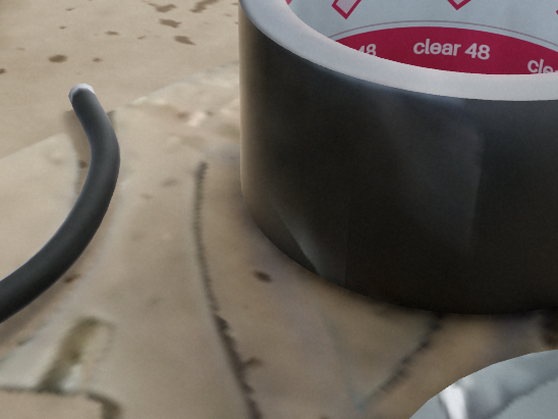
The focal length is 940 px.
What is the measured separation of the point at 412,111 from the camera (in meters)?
0.163

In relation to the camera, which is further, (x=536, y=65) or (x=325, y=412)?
(x=536, y=65)

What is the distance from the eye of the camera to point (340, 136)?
17.4cm

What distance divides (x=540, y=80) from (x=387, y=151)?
3.0 cm

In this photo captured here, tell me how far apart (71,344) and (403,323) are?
6.5 centimetres

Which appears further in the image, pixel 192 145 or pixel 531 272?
pixel 192 145

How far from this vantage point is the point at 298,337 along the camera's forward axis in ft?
0.597

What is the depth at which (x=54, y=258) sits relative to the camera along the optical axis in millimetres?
188

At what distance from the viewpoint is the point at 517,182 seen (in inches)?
6.64

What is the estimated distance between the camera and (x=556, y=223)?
0.576 feet

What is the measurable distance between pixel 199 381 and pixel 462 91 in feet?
0.231

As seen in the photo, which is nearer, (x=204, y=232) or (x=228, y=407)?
(x=228, y=407)

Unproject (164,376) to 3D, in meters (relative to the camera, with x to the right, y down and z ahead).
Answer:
(-0.021, 0.031, 0.173)

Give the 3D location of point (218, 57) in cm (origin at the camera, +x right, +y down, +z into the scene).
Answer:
(-1.8, -4.6, 28.1)

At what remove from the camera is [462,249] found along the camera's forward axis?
177 mm

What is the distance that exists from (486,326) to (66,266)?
0.085 m

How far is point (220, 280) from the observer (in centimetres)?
19.6

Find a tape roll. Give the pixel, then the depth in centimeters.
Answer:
(408, 42), 24.9 centimeters
